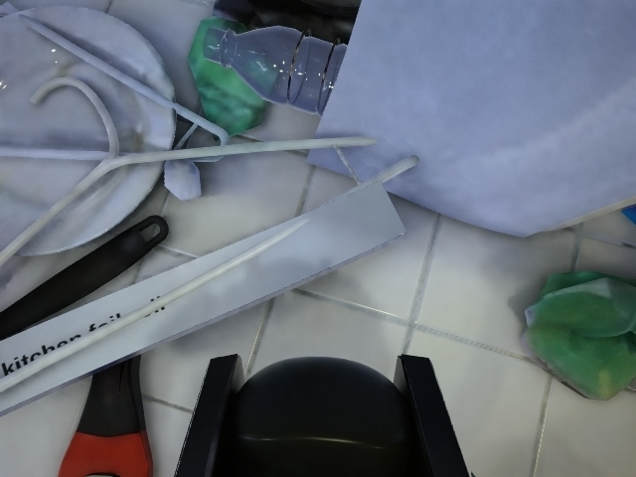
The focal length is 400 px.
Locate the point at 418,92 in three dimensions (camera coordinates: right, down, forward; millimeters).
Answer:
(61, -89, 240)

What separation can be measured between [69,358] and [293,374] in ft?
0.755

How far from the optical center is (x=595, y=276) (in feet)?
0.975

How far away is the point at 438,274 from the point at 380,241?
8.1 centimetres

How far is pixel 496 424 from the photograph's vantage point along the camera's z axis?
29.8cm

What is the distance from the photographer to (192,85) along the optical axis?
13.63 inches

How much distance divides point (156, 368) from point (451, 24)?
302 millimetres

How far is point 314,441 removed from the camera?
67mm

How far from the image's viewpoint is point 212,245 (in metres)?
0.322

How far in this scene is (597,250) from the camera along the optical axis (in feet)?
1.046

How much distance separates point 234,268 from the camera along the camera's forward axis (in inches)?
10.18

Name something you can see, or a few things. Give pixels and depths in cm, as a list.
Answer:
- plastic bottle (282, 71): 29.3 cm
- green cloth (572, 340): 29.1 cm
- white hangers (5, 255): 27.8 cm
- black utensil (95, 276): 31.2 cm
- kitchen foil box (340, 223): 26.6 cm
- white hanger (81, 54): 32.4 cm

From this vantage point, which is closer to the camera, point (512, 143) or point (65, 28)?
point (512, 143)

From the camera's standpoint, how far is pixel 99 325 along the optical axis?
9.86 inches

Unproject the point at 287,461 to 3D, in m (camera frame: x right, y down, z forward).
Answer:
(-0.005, 0.039, 0.069)

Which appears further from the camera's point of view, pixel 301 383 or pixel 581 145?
pixel 581 145

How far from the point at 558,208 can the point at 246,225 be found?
0.223m

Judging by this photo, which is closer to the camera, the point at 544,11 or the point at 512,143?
the point at 544,11
